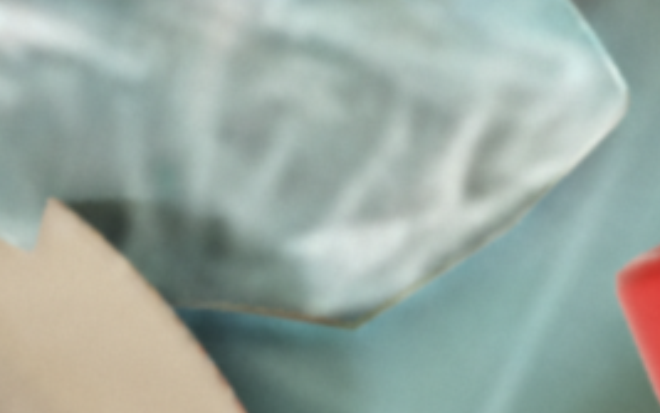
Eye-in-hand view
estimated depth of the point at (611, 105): 245 millimetres
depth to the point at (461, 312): 270 millimetres
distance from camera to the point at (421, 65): 248 millimetres
